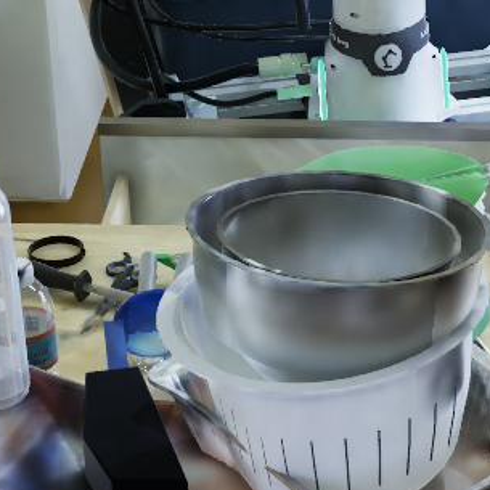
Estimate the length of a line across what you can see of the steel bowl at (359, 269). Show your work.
Actual span ≈ 22.9 cm
Edge pixels: (194, 276), (479, 276)
Span in the image = 479 - 194 = 285 px
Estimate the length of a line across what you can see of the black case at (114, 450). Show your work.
Actual span ≈ 7.7 cm
Edge pixels: (83, 454), (171, 444)
Span in the image = √((171 - 83)² + (454 - 444)²) = 89 px
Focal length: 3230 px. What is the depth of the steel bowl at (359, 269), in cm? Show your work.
Depth = focal length · actual span / span in the image = 3230 · 22.9 / 285 = 259.5 cm
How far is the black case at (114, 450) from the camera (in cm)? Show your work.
Depth = focal length · actual span / span in the image = 3230 · 7.7 / 89 = 279.4 cm
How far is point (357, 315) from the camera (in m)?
2.53
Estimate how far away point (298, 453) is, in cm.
258.4
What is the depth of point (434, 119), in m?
3.91
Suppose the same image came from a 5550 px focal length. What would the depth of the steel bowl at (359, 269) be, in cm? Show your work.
Depth = focal length · actual span / span in the image = 5550 · 22.9 / 285 = 445.9 cm
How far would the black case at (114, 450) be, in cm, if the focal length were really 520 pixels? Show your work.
Depth = focal length · actual span / span in the image = 520 · 7.7 / 89 = 45.0 cm
